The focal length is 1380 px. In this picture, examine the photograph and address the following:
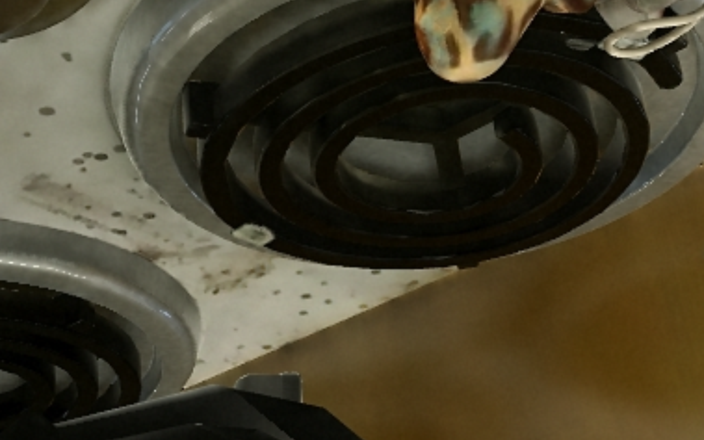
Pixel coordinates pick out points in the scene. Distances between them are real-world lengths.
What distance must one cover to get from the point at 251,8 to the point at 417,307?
15.1 centimetres

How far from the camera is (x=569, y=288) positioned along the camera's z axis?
13.83 inches

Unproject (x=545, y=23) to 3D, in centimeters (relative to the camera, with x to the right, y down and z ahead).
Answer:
(3.5, -3.5, 24.8)

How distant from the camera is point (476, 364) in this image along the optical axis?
0.36m

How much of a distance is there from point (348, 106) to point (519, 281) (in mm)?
109

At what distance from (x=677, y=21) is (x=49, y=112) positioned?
0.464 feet

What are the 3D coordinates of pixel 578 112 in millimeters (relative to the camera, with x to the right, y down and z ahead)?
(46, -22, 277)

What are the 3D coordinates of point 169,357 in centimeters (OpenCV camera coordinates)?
(-5.0, 3.8, 38.1)

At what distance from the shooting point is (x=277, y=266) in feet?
1.20

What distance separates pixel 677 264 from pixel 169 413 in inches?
11.23

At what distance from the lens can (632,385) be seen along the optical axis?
1.085 ft

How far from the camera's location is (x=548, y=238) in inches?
12.78

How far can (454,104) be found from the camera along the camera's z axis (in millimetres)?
288

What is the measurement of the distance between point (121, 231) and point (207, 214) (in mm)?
36

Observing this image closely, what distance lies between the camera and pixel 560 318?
1.149 feet

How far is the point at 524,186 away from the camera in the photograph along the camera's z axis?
301 mm

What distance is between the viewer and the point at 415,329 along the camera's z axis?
38.0 cm

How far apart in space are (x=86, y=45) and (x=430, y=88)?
68 millimetres
